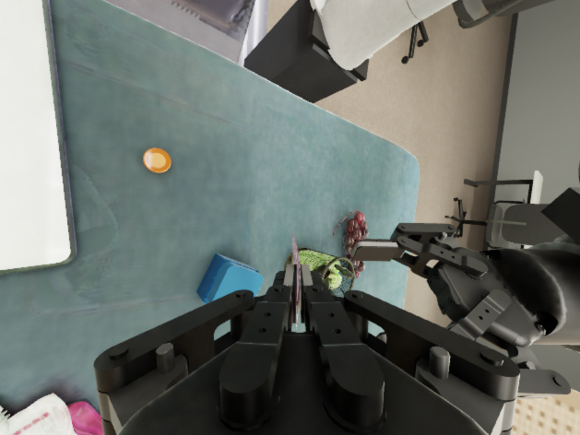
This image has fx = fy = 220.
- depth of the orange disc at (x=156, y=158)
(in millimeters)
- 265 millimeters
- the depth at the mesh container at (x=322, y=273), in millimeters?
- 336 millimeters
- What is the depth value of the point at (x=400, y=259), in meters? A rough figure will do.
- 0.21 meters
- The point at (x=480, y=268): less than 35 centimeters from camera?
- yes
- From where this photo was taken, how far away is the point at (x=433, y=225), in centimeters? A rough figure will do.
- 22 centimeters
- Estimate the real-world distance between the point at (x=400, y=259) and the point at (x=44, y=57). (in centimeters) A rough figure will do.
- 39 centimeters
